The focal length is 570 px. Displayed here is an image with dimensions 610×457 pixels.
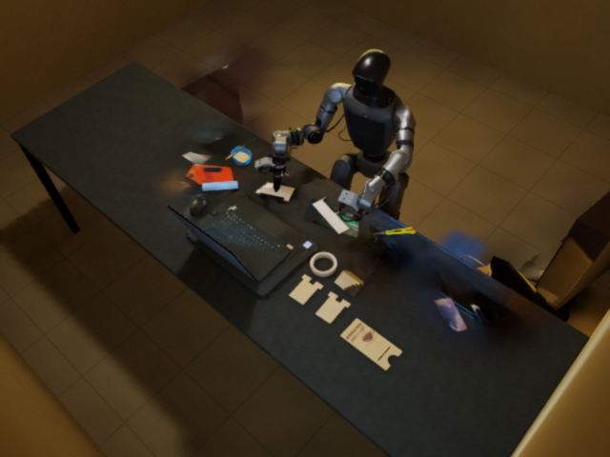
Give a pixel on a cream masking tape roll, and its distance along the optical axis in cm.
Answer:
(316, 255), 209.9 cm

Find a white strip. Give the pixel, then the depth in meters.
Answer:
[334,221], 2.209 meters

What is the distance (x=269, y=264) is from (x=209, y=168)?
0.597 m

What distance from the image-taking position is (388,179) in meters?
1.959

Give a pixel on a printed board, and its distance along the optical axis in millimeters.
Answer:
(376, 345), 1877 millimeters

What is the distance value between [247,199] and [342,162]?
0.464 m

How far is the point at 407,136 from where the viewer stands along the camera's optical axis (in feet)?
6.604

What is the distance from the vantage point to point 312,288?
6.652 feet

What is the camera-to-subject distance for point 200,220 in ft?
7.317

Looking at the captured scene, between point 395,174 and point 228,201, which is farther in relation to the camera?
point 228,201

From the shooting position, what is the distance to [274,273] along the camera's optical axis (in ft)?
6.752

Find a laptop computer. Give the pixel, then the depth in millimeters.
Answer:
(253, 238), 2149 millimeters

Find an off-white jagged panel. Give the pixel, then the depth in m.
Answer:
(270, 190), 2.326 m

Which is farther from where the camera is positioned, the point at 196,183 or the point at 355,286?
the point at 196,183

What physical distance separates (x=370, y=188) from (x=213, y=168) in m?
0.789

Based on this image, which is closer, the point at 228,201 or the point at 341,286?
the point at 341,286

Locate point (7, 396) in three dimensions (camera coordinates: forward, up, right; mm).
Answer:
(980, -287, -508)

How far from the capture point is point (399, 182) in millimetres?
2378

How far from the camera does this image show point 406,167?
198.9 centimetres

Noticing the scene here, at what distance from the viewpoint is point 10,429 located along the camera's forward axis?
2.402ft

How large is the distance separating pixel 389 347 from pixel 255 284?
0.513 meters

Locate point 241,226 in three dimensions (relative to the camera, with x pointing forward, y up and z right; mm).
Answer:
(2190, 9, -242)
